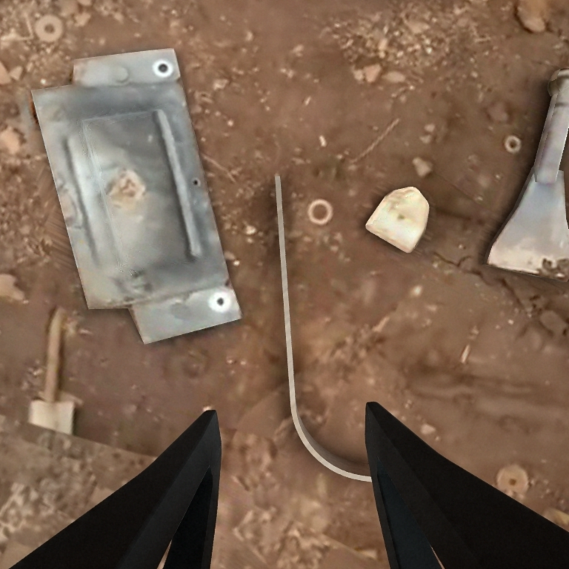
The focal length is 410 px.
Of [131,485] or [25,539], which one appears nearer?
[131,485]

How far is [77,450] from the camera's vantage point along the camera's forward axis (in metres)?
0.276

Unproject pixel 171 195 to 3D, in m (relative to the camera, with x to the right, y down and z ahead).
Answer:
(-0.070, -0.055, 0.255)

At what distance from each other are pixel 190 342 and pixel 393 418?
0.198 metres

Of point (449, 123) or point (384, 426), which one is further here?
point (449, 123)

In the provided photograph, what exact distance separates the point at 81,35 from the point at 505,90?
0.283 m

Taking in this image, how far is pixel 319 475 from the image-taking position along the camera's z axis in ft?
0.897

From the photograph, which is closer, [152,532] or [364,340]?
[152,532]

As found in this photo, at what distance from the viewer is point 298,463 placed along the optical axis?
0.898ft

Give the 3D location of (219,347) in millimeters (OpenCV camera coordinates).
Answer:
(-43, 42, 275)

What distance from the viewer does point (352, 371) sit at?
0.896ft

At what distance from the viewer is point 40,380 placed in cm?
27.7

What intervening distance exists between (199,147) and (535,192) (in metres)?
0.219

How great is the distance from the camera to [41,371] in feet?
0.907

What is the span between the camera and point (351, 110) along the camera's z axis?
0.898ft

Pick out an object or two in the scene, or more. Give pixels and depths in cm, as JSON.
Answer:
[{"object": "grey metal cover plate", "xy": [173, 276], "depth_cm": 26.9}, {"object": "grey bent flat bar", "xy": [324, 455], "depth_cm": 26.1}, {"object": "cream-white angular chunk", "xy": [390, 216], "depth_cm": 26.2}, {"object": "grey flat chisel", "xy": [536, 223], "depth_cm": 26.5}]

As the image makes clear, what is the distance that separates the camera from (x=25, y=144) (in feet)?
0.910

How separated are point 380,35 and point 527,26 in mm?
97
